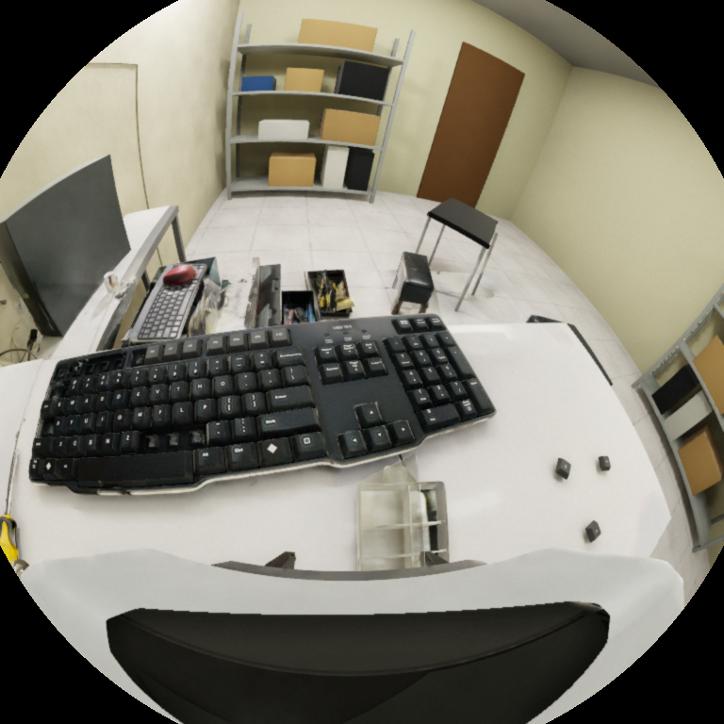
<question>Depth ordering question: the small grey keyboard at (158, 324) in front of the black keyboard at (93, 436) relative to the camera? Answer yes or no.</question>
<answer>no</answer>
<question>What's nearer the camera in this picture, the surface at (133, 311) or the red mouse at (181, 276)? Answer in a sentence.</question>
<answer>The red mouse at (181, 276) is closer.</answer>
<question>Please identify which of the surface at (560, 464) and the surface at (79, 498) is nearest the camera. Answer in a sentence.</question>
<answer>The closer one is the surface at (79, 498).</answer>
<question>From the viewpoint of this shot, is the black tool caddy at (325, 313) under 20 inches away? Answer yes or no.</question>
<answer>no</answer>
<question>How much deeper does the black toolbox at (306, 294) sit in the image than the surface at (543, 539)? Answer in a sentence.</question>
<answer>It's 42.6 inches deeper.</answer>
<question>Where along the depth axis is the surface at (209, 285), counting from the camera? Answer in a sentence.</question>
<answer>Its depth is about 25.8 inches.</answer>
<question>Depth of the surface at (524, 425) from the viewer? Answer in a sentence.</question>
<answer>It's about 9.8 inches away.</answer>
